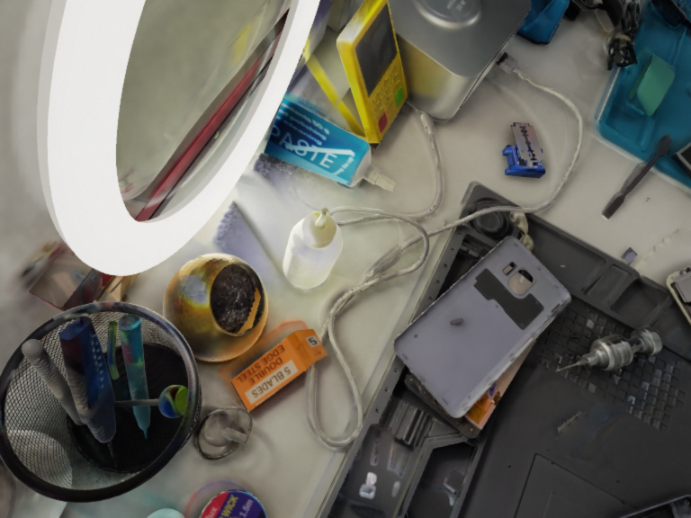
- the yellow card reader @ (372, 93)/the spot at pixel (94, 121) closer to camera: The spot at pixel (94, 121).
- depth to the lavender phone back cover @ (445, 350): 37.0 centimeters.
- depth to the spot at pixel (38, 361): 24.0 centimeters.
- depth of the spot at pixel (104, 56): 15.9 centimeters.
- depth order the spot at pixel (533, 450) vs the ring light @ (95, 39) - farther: The spot at pixel (533, 450).
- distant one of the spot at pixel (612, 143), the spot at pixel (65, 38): The spot at pixel (612, 143).
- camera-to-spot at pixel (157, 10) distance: 24.0 centimeters.
